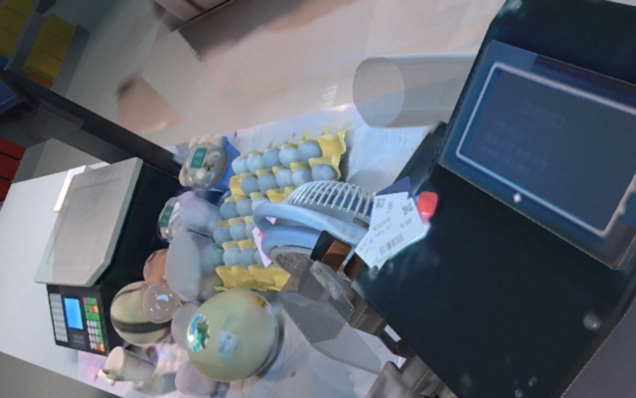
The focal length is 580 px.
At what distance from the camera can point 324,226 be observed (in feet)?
2.21

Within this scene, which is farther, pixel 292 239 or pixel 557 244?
pixel 292 239

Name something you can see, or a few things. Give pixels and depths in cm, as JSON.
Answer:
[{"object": "weighing scale", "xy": [95, 212], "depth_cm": 135.6}, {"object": "translucent brownish sphere", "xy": [154, 306], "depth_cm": 108.0}, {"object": "pale green melon", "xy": [213, 339], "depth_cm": 91.2}, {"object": "white cup", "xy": [136, 365], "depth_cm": 119.1}]

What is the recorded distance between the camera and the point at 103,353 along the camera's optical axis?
4.227 feet

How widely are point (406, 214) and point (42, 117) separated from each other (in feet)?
3.57

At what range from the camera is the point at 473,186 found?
367 mm

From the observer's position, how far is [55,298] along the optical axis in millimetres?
1443

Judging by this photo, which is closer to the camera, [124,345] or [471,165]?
[471,165]

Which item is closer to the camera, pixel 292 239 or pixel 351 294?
pixel 351 294

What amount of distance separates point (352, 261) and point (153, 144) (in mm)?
1071

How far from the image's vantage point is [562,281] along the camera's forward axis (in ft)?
1.02

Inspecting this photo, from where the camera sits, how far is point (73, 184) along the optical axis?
1521 mm

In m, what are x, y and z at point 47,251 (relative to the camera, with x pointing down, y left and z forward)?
(0.131, 0.679, 1.465)

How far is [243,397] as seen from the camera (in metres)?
1.01

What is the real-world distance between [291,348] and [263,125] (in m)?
0.53

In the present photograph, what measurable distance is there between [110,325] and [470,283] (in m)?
1.10

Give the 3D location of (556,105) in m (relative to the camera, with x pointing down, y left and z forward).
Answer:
(-0.050, -0.130, 0.317)

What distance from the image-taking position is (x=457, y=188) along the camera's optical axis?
1.240 ft
